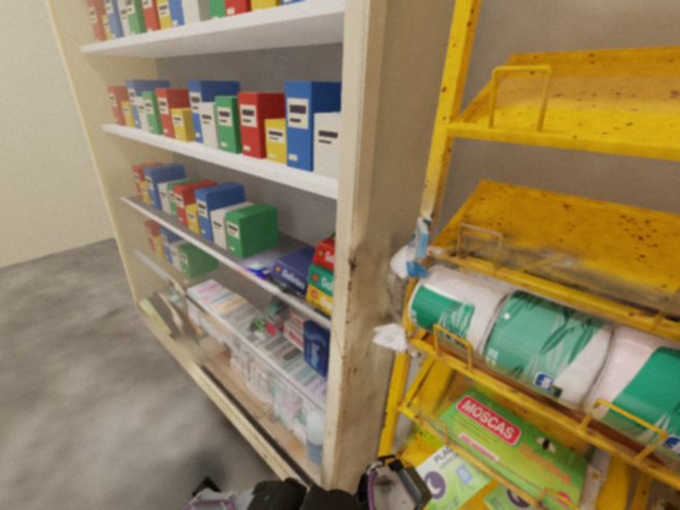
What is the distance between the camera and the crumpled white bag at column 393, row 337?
around 497 millimeters

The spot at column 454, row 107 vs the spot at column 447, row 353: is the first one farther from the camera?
no

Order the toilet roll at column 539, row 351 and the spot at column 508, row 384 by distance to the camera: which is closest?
the toilet roll at column 539, row 351

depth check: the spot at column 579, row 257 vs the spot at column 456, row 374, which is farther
the spot at column 456, row 374

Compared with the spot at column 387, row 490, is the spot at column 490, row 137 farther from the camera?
no

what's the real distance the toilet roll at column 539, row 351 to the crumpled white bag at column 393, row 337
around 192 millimeters

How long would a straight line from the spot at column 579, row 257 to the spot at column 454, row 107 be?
around 224 millimeters

